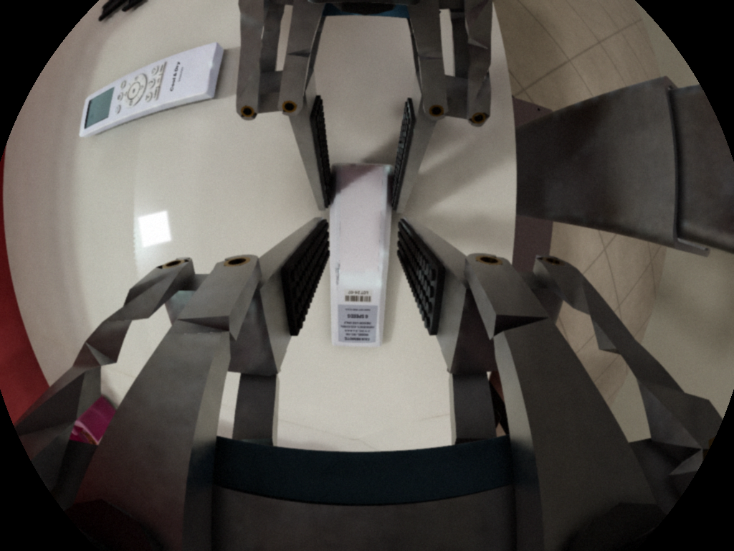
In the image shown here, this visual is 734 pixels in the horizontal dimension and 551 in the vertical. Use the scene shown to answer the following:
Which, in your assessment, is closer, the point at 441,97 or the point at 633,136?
the point at 441,97

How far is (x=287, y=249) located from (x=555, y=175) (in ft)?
1.001

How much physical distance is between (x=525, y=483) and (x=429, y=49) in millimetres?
103

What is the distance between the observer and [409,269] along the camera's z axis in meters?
0.098

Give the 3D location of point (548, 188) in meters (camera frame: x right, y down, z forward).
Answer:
(0.215, -0.103, 0.250)

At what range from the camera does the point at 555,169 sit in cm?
23.1

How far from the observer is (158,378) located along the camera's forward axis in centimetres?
1.9

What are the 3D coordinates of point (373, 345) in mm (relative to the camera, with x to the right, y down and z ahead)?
(5, 54, 200)

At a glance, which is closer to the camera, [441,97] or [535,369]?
[535,369]

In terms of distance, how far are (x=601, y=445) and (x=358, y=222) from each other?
0.530 feet

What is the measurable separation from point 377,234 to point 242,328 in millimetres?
126

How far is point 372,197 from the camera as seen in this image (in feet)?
0.522

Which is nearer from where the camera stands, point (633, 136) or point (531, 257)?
point (633, 136)

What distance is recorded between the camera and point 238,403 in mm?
48

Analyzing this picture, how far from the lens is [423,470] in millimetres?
17

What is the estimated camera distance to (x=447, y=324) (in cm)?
6.1

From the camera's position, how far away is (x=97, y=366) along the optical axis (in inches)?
0.76
